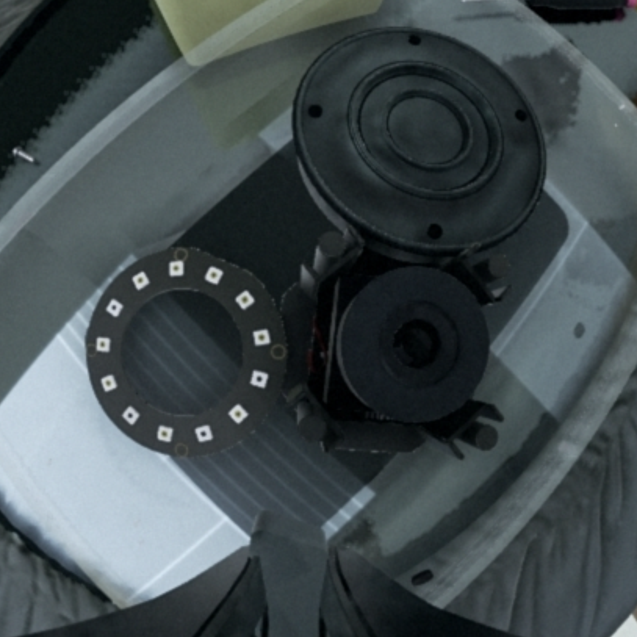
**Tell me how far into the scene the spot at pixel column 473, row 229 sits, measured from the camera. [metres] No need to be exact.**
0.10 metres

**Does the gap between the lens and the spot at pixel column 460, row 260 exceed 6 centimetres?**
yes

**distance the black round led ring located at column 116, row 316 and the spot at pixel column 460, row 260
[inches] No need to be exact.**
4 inches

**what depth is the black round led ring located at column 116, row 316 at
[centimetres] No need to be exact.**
11 centimetres

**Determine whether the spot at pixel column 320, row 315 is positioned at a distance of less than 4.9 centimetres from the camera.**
no

